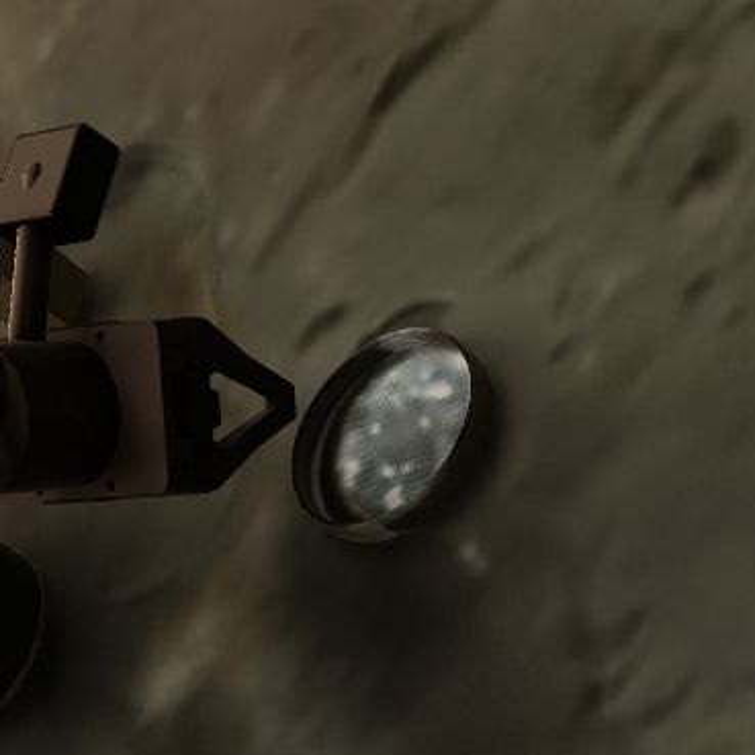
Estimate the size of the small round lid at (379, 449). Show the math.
Real size ≈ 9.3 cm
Edge pixels: (318, 521), (466, 349)
Size in the image = √((466 − 318)² + (521 − 349)²) = 227 px
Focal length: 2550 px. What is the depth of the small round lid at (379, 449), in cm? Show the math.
Depth = focal length × real size ÷ size in the image = 2550 × 9.3 ÷ 227 = 104.5 cm
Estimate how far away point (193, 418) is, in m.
0.967
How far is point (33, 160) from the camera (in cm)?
97.2
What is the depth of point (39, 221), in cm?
95.7
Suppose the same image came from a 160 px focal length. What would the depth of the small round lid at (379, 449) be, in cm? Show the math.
Depth = focal length × real size ÷ size in the image = 160 × 9.3 ÷ 227 = 6.6 cm
